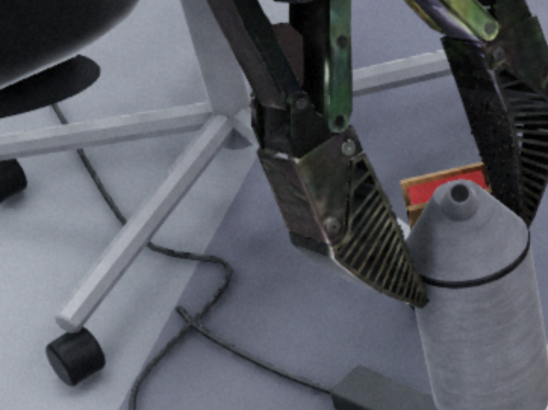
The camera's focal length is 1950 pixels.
Relative to the camera, the bee smoker located at <486, 256> sits at a depth of sixty-six centimetres.
The range from the camera to point <6, 357> is two hundred twenty-eight centimetres.
The segment joining the office chair located at <230, 97> and point <267, 152> has a length of one hundred sixty-seven centimetres.
The camera is separated from the office chair located at <230, 97> by two hundred thirty-one centimetres.
Taking depth into account, point <330, 52> and point <6, 357> are one hundred seventy centimetres apart.
Looking at point <203, 267> and point <267, 152>, what sits nearer the lens is point <267, 152>.
